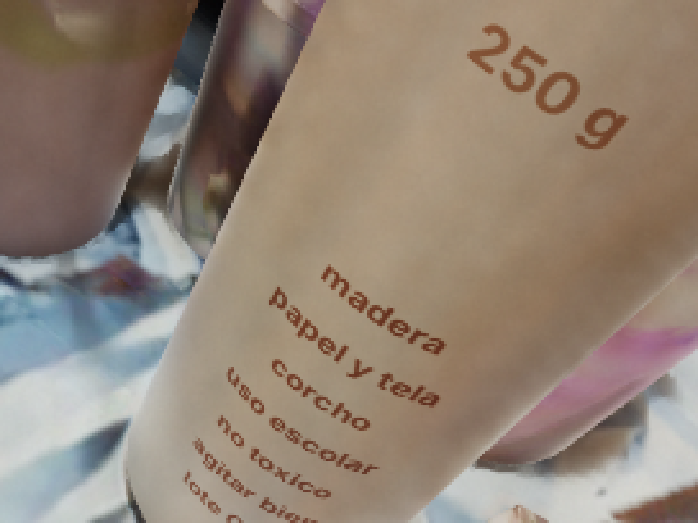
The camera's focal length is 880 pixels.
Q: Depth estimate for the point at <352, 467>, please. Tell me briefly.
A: Around 13.4 cm.
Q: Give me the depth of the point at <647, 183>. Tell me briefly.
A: I'd say 9.5 cm.
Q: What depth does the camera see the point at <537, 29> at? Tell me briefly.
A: 8.7 cm from the camera.
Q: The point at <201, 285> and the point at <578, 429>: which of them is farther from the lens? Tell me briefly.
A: The point at <578, 429> is more distant.
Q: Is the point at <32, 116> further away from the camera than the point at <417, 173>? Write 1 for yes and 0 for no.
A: 1
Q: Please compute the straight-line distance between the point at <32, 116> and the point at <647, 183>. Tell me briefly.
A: Estimated: 12.3 cm.
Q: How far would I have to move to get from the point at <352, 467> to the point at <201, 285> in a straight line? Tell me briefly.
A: That's roughly 3.9 cm.
